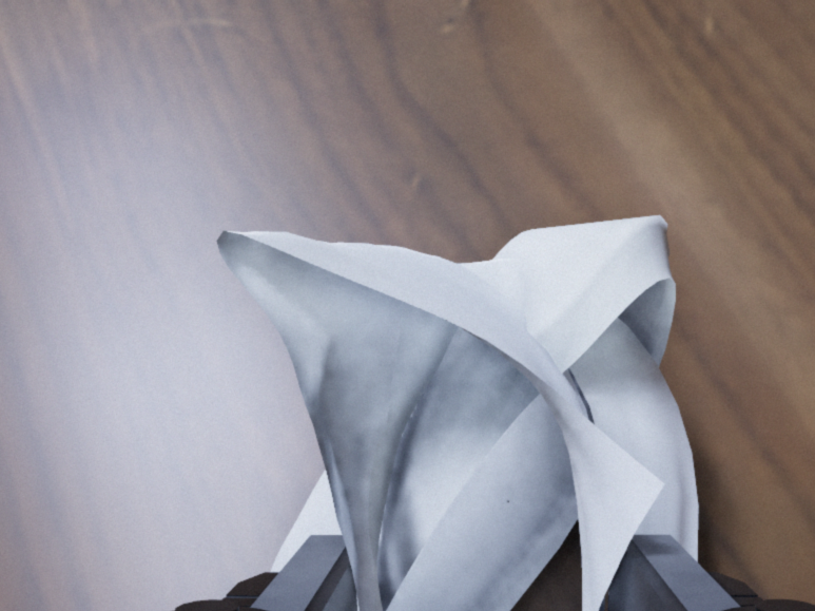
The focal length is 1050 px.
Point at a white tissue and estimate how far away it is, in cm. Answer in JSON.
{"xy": [442, 458], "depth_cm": 13.4}
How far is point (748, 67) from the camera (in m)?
0.220
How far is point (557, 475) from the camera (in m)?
0.178
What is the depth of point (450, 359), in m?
0.145
